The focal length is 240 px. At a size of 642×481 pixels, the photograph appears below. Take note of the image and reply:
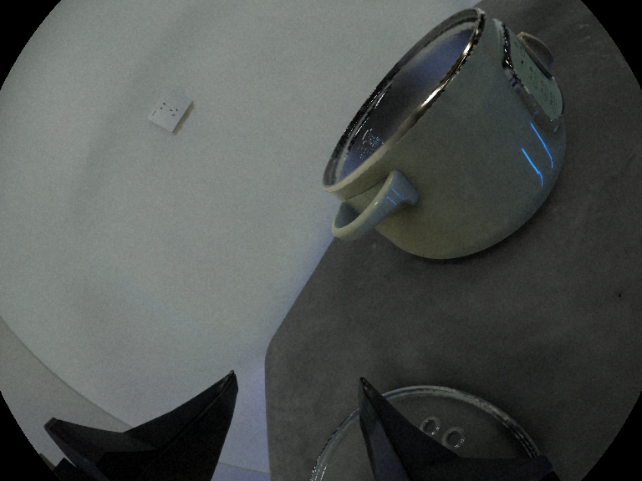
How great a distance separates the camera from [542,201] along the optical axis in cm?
12.2

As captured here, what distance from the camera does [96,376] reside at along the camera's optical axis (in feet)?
1.587

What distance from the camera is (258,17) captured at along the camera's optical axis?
0.421 meters

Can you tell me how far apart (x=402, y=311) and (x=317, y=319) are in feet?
0.671

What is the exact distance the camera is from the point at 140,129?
16.59 inches

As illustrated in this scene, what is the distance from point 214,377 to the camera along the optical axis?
56.9 centimetres

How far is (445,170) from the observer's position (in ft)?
0.407

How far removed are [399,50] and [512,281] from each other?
0.671 meters

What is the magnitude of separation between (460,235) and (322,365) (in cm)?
26.1

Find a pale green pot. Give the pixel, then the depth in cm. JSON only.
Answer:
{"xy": [498, 123], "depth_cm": 10.0}

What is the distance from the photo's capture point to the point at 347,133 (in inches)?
12.05

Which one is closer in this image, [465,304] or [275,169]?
[465,304]

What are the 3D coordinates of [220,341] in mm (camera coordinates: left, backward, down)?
(259, -555, 261)

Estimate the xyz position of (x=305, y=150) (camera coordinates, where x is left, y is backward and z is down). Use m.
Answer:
(0.034, -0.516, -0.199)

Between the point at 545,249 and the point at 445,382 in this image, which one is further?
the point at 445,382

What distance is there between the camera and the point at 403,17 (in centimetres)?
48.8

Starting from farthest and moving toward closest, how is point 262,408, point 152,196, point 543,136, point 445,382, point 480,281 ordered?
point 262,408, point 152,196, point 480,281, point 445,382, point 543,136

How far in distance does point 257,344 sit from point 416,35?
3.251 feet
